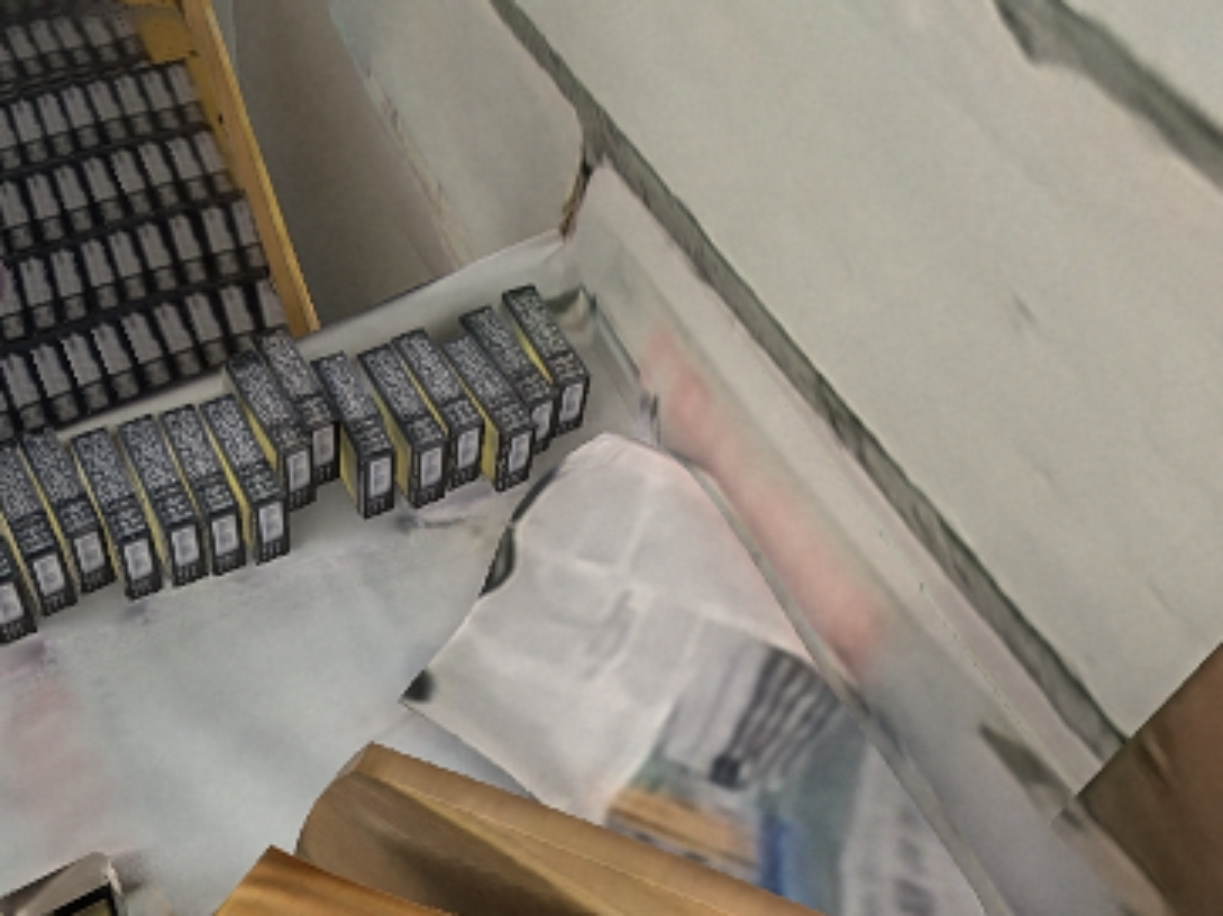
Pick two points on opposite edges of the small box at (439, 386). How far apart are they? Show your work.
Real size ≈ 7.9 cm
Opposite edges: (417, 330), (475, 478)
Apparent size = sqrt((475 - 417)^2 + (478 - 330)^2) = 159 px
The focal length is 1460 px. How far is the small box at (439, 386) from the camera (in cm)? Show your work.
Distance = focal length * real size / apparent size = 1460 * 7.9 / 159 = 72.5 cm
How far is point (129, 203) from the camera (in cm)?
96.7
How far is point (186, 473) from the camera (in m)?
0.672
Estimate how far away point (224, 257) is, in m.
0.938
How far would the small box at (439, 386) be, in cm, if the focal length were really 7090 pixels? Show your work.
Distance = focal length * real size / apparent size = 7090 * 7.9 / 159 = 352.3 cm
